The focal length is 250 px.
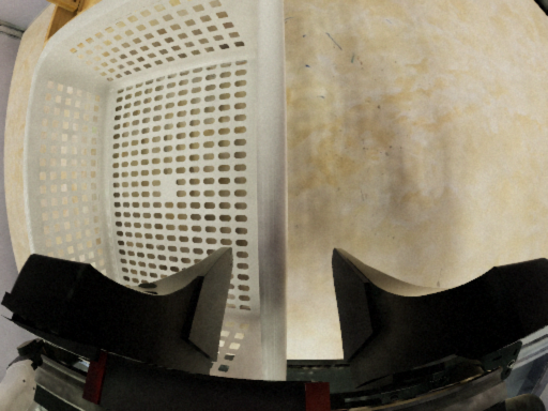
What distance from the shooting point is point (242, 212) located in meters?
0.227

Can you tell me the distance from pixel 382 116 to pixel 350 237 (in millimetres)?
114

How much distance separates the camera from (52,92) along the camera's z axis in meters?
0.172

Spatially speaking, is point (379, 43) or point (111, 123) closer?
point (379, 43)

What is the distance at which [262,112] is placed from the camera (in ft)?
0.367

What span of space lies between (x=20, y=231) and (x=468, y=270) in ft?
2.498

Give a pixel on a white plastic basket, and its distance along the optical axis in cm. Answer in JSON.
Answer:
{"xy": [267, 267], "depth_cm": 12.0}

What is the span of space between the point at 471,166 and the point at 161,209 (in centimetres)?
31.8

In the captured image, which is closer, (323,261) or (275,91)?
(275,91)

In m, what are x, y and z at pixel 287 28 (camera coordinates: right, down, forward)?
(0.013, -0.177, 0.204)

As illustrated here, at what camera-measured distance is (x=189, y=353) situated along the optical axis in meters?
0.080

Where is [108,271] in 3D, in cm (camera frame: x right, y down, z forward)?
(-20.9, 8.3, 25.8)

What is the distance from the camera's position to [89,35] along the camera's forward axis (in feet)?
0.479

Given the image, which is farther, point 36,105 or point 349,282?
point 36,105

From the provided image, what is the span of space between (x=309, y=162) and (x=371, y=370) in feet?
0.569

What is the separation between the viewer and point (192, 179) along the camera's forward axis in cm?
23.9

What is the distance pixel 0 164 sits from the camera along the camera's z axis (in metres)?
0.356

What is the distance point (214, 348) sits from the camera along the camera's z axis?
0.103m
